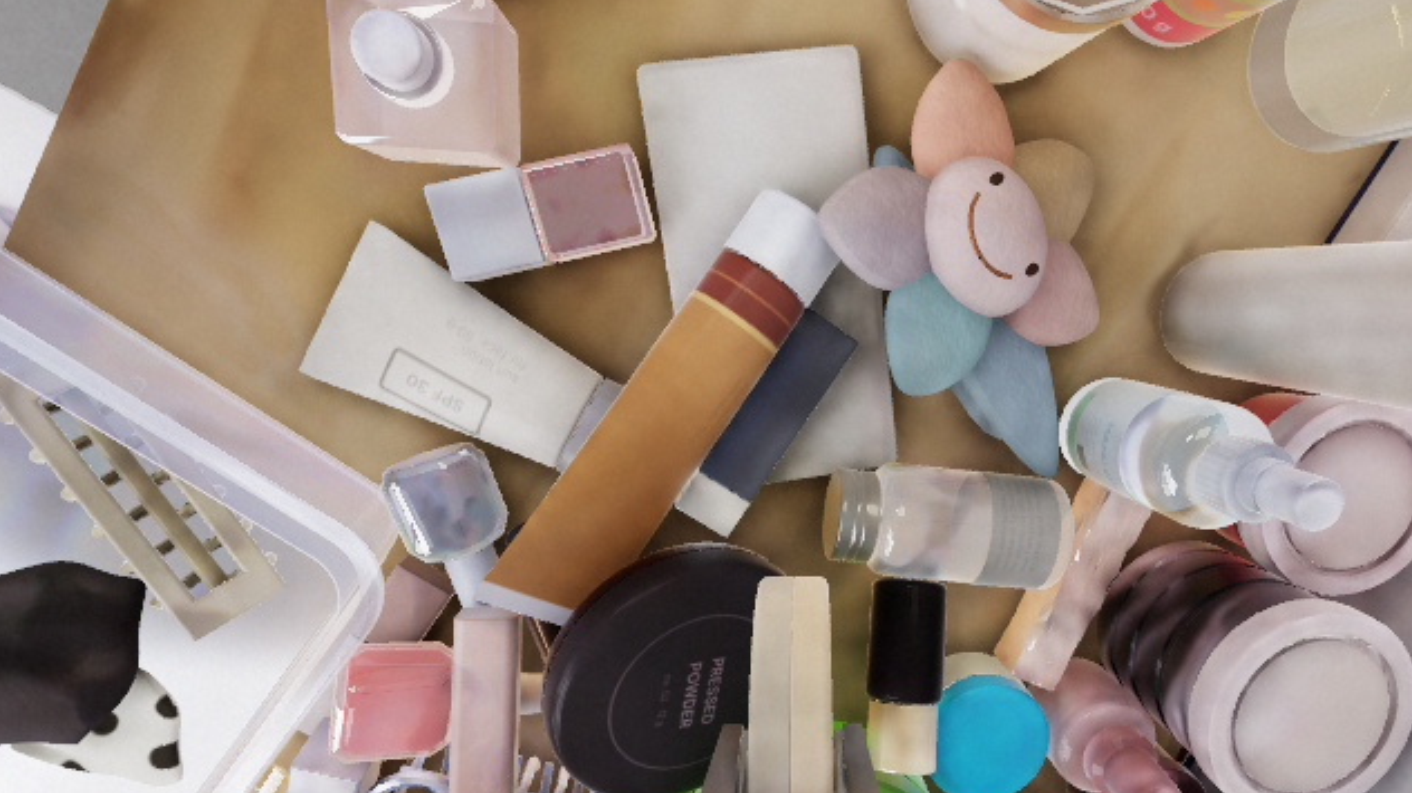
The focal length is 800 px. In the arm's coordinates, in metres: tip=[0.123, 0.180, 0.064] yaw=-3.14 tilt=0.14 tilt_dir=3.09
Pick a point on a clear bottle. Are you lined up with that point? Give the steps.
Clear bottle: pixel (968, 521)
Spot straight below the gripper: (772, 659)
Offset right in the picture ≈ 0.068 m
Offset up in the picture ≈ 0.028 m
Picture right, in the arm's axes = (cos(yaw), sin(yaw)) = (cos(-3.14), sin(-3.14)) = (-1.000, -0.002)
Picture up, in the arm's axes = (-sin(yaw), cos(yaw)) = (0.002, -1.000)
Move = offset right × picture right + offset up × picture up = 0.068 × (-1.000, -0.002) + 0.028 × (0.002, -1.000) = (-0.068, -0.028) m
Goal = tip + move = (0.123, 0.180) + (-0.068, -0.028) = (0.055, 0.152) m
Length of the move = √((-0.068)² + (-0.028)²) = 0.074 m
Lined up (within 0.02 m)? 0.074 ≥ 0.02, so no
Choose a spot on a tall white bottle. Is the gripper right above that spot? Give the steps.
Tall white bottle: pixel (1341, 295)
Spot straight below the gripper: (772, 659)
Offset right in the picture ≈ 0.152 m
Offset up in the picture ≈ 0.101 m
Picture right, in the arm's axes = (cos(yaw), sin(yaw)) = (cos(-3.14), sin(-3.14)) = (-1.000, -0.002)
Picture up, in the arm's axes = (-sin(yaw), cos(yaw)) = (0.002, -1.000)
Move = offset right × picture right + offset up × picture up = 0.152 × (-1.000, -0.002) + 0.101 × (0.002, -1.000) = (-0.152, -0.101) m
Goal = tip + move = (0.123, 0.180) + (-0.152, -0.101) = (-0.029, 0.079) m
Length of the move = √((-0.152)² + (-0.101)²) = 0.182 m
Lined up (within 0.02 m)? 0.182 ≥ 0.02, so no
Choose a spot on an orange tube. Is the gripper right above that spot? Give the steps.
Orange tube: pixel (724, 356)
Spot straight below the gripper: (772, 659)
Offset right in the picture ≈ -0.010 m
Offset up in the picture ≈ 0.083 m
Picture right, in the arm's axes = (cos(yaw), sin(yaw)) = (cos(-3.14), sin(-3.14)) = (-1.000, -0.002)
Picture up, in the arm's axes = (-sin(yaw), cos(yaw)) = (0.002, -1.000)
Move = offset right × picture right + offset up × picture up = -0.010 × (-1.000, -0.002) + 0.083 × (0.002, -1.000) = (0.010, -0.083) m
Goal = tip + move = (0.123, 0.180) + (0.010, -0.083) = (0.133, 0.097) m
Length of the move = √(0.010² + (-0.083)²) = 0.084 m
Lined up (within 0.02 m)? 0.084 ≥ 0.02, so no
